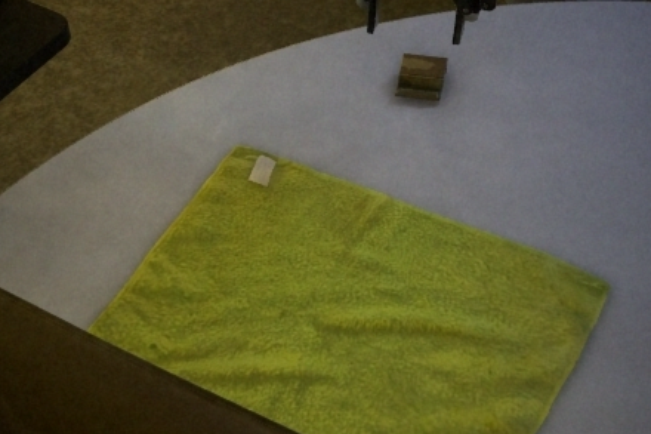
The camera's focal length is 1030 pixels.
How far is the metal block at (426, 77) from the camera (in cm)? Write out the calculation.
Real span: about 4.3 cm
Endpoints: (399, 74), (444, 79)
Span in pixels = sqrt((444 - 399)^2 + (79 - 74)^2) = 45 px
Distance from the camera = focal length * real span / span in pixels = 1030 * 4.3 / 45 = 98.4 cm
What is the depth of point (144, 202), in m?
0.948
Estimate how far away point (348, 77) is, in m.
1.023
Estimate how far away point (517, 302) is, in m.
0.826
